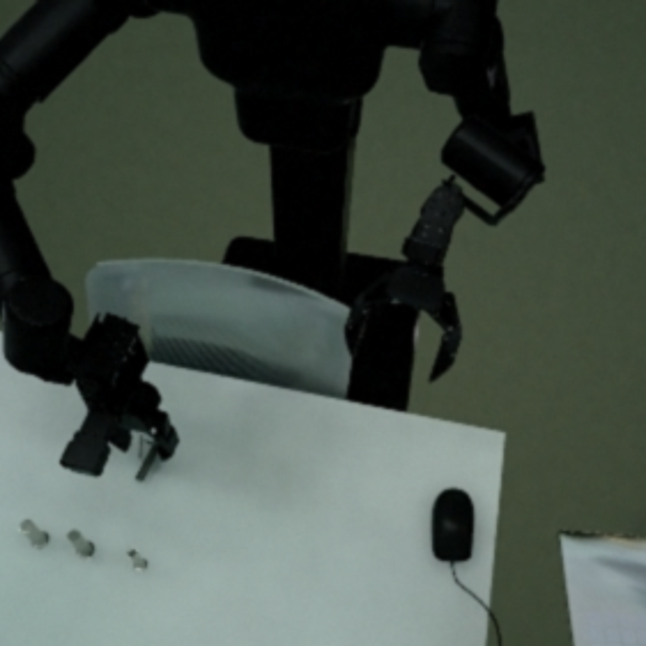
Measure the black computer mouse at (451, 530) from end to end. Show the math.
Physical size ≈ 11.0 cm
Opposite edges: (451, 487), (451, 560)
Apparent size = 560 - 487 = 73 px
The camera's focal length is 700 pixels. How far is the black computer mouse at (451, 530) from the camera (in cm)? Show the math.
Distance = focal length · physical size / apparent size = 700 · 11.0 / 73 = 105.5 cm
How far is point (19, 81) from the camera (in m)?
0.885
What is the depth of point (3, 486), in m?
1.102
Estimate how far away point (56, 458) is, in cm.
112.9
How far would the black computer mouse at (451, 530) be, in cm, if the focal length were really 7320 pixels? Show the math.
Distance = focal length · physical size / apparent size = 7320 · 11.0 / 73 = 1103.0 cm
